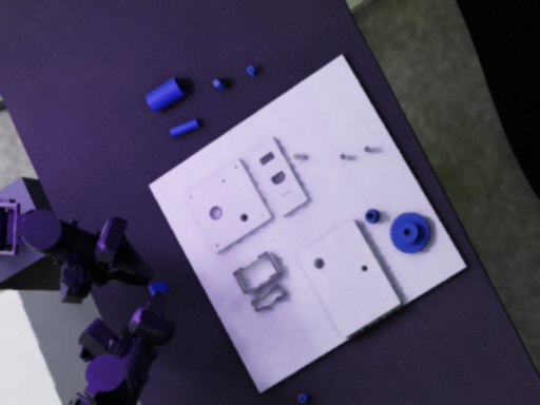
(1) Out of the point at 3,350 and the large blue cylinder at 169,91, which one is the farther away? Answer in a sentence.
Solution: Given the point at 3,350 and the large blue cylinder at 169,91, the farther one from the lens is the point at 3,350.
(2) Out of the point at 51,398 and the point at 398,225, which one is the farther away? Answer in a sentence.
Solution: Given the point at 51,398 and the point at 398,225, the farther one from the lens is the point at 51,398.
(3) So how far away from us is the white task board at 244,227 in this picture? Answer in a sentence.
Solution: The camera sees the white task board at 244,227 at a depth of 241 cm.
